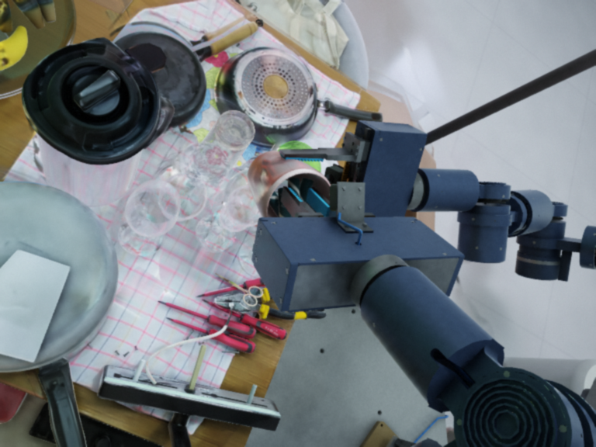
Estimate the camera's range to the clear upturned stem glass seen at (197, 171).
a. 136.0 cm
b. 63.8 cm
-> b
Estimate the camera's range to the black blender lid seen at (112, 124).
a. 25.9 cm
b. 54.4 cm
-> b
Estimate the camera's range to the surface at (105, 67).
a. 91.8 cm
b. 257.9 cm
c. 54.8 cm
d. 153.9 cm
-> c
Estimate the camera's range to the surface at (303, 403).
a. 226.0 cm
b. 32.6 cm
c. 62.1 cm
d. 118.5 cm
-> d
